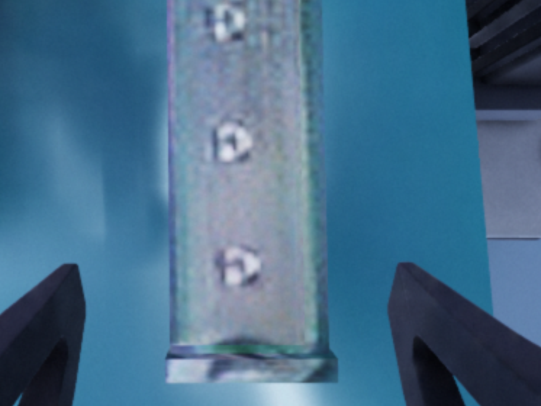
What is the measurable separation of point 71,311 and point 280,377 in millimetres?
50

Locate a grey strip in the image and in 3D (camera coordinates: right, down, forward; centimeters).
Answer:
(219, 126), at (-1.2, -1.8, 12.8)

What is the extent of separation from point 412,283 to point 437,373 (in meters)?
0.02

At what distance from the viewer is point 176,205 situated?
4.99 inches

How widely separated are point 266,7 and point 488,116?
2.215ft

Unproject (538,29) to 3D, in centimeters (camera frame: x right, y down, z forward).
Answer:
(24.8, -16.3, 53.7)

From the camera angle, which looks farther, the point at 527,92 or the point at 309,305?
the point at 527,92

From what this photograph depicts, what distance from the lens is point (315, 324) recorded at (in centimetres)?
13.2

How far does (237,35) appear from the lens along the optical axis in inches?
5.05

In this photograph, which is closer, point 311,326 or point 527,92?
point 311,326

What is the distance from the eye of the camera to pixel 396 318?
11.6 cm

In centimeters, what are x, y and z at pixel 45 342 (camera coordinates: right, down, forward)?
(-3.8, 2.4, 8.9)

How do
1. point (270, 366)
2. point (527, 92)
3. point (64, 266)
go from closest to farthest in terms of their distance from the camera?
1. point (64, 266)
2. point (270, 366)
3. point (527, 92)

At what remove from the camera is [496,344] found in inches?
3.21

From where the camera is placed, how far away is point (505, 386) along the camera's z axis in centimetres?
7.7

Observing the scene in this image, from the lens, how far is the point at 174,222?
0.416 ft

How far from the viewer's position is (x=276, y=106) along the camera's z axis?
129 millimetres

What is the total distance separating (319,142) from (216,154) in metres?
0.03
